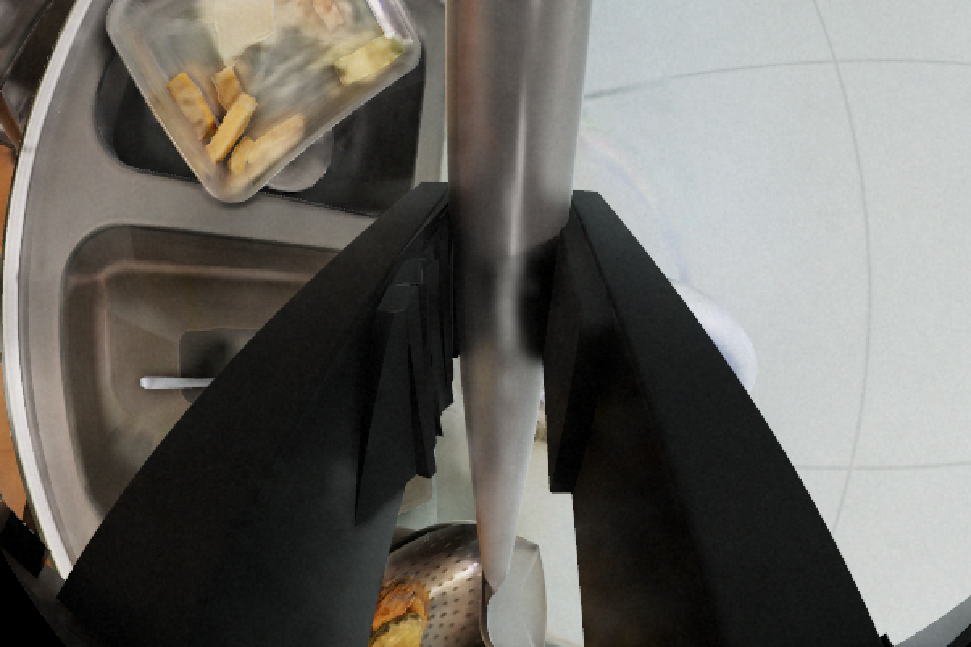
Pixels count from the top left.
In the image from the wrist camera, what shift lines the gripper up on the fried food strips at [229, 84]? left 11.2 inches, up 2.9 inches
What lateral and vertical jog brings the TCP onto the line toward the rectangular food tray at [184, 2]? left 13.0 inches, up 6.8 inches
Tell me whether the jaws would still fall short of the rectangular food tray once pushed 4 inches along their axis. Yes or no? yes
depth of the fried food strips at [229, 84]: approx. 11.7 inches
